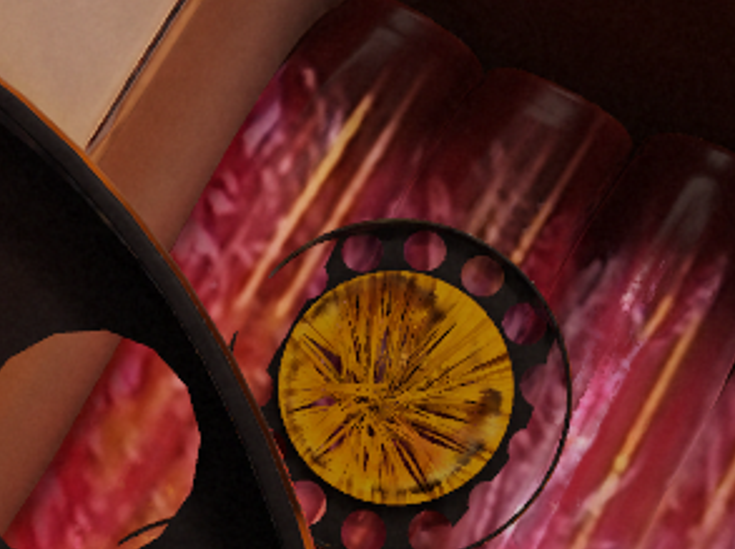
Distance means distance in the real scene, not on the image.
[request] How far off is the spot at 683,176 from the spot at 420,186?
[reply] 12.5 centimeters.
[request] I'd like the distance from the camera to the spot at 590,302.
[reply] 53.4 centimeters.
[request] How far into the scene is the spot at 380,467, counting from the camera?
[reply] 53.0 centimeters.
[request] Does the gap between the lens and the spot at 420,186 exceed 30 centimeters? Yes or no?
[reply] Yes.
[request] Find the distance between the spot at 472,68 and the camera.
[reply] 59.2 centimeters.
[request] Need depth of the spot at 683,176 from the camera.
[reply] 54.3 centimeters.
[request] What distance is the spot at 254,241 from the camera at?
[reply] 54.3 centimeters.
